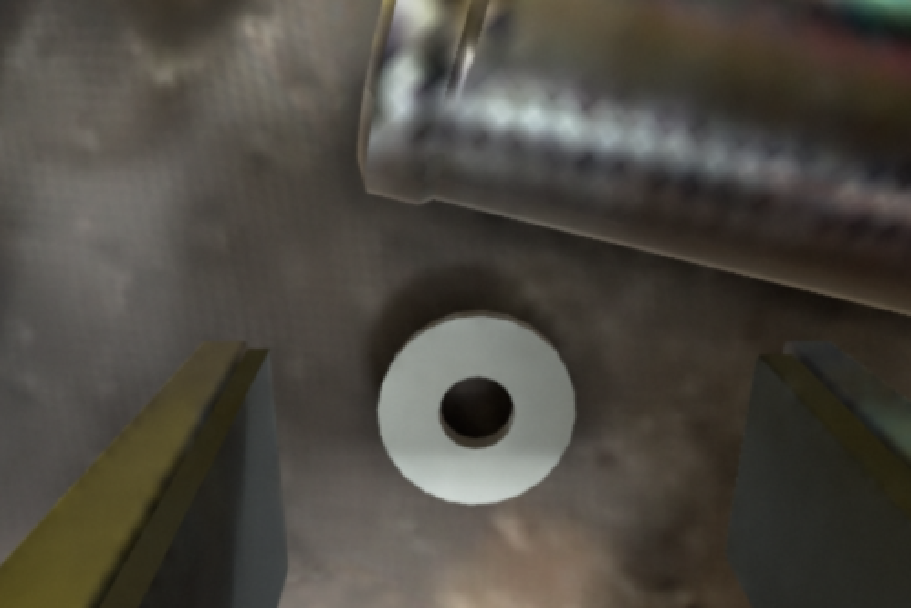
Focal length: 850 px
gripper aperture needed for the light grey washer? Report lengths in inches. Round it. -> 1 in
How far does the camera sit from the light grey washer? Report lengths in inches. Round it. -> 4 in
